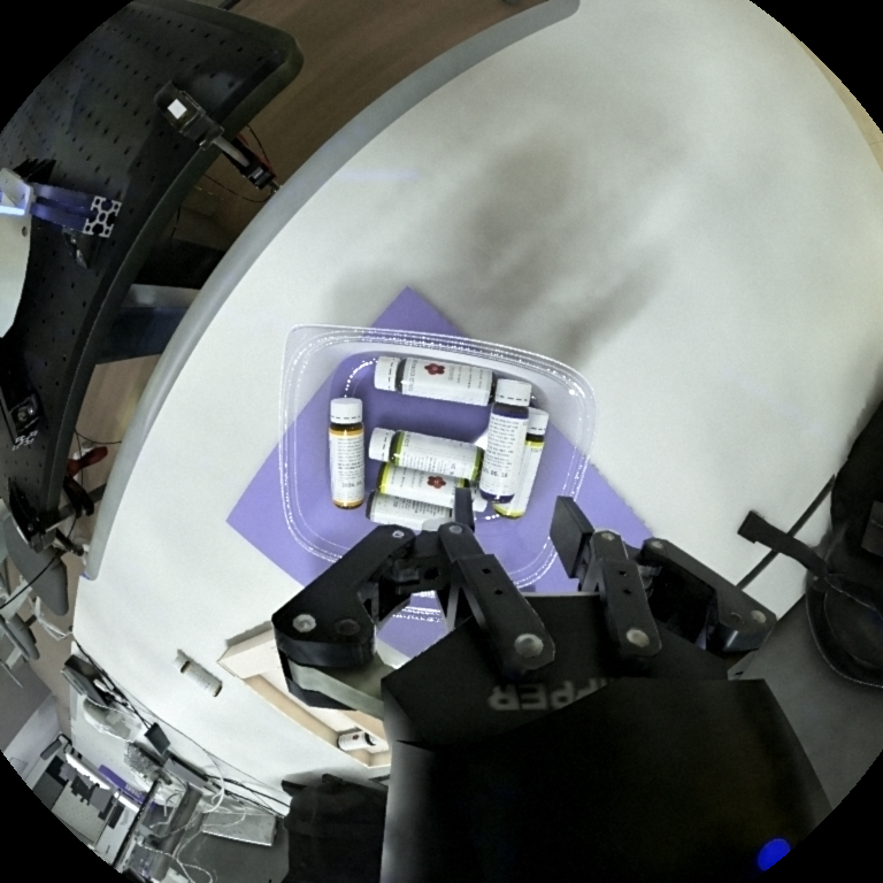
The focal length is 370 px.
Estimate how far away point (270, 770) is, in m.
0.487
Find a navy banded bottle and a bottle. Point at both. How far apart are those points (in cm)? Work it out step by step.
Navy banded bottle: pixel (508, 443), depth ≈ 22.3 cm
Bottle: pixel (443, 448), depth ≈ 24.5 cm
Gap across the image ≈ 4.0 cm
Depth gap = 24.5 − 22.3 = 2.2 cm
Total distance = √(gap across the image² + depth gap²) = √(4.0² + 2.2²) = 4.6 cm
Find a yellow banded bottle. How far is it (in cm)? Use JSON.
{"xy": [440, 485], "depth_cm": 25.1}
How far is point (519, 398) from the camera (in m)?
0.218
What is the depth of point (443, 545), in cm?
11.2
